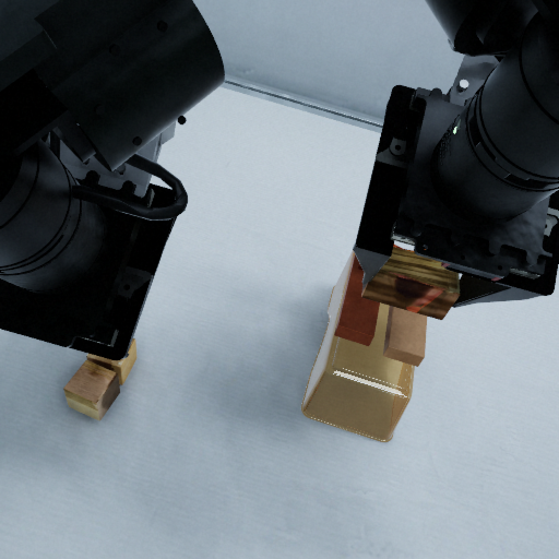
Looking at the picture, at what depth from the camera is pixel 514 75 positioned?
0.185m

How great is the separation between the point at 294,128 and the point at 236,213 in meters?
0.210

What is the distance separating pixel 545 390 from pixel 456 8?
0.414m

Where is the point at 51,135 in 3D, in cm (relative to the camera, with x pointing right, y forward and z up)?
(-11.5, 26.3, 7.3)

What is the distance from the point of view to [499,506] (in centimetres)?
41.3

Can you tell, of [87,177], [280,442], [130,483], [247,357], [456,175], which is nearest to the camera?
[456,175]

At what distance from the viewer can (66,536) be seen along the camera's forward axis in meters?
0.349

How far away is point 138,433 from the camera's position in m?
0.404

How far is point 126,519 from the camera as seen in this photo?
0.362 meters

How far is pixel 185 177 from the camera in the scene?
0.623 m

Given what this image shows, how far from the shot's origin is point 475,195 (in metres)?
0.242

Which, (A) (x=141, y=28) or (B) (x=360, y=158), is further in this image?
(B) (x=360, y=158)

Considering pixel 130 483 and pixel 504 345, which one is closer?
pixel 130 483

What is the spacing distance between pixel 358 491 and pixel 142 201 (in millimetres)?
276

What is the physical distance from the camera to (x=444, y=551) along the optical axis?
0.383 m

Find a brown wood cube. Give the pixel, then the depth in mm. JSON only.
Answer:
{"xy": [82, 387], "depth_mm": 391}

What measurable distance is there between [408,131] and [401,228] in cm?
6.4

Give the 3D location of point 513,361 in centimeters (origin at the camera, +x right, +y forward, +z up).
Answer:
(23.3, 51.5, -8.2)
